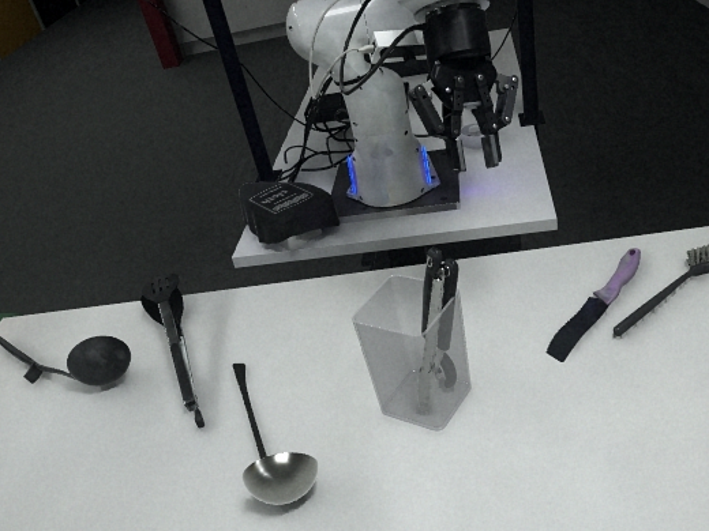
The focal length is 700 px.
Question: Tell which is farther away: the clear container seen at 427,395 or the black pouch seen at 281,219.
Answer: The black pouch

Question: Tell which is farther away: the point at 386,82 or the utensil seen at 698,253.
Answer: The point at 386,82

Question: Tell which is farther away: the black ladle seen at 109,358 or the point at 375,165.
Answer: The point at 375,165

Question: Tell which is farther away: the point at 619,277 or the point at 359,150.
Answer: The point at 359,150

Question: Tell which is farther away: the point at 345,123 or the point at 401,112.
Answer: The point at 345,123

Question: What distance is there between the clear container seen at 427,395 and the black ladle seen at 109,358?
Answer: 1.7 feet

